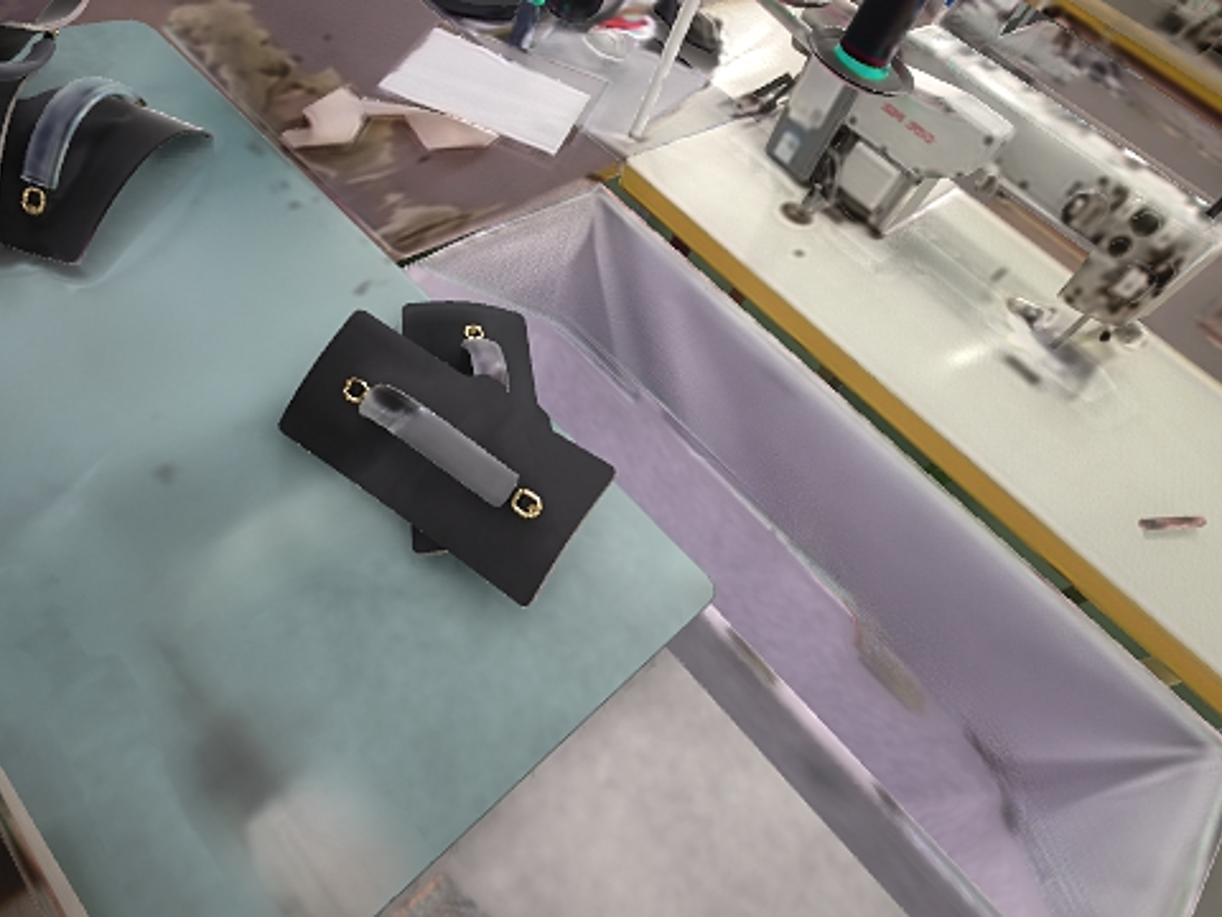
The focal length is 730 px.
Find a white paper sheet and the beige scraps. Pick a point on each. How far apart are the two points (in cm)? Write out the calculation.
White paper sheet: pixel (449, 70), depth: about 98.7 cm
Beige scraps: pixel (441, 131), depth: about 90.2 cm
Gap across the image: about 12.0 cm
Depth gap = 98.7 - 90.2 = 8.5 cm
Straight-line distance = sqrt(gap across the image^2 + depth gap^2) = sqrt(12.0^2 + 8.5^2) = 14.7 cm
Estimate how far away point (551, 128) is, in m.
0.971
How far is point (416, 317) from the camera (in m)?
0.681
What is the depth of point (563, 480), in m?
0.545
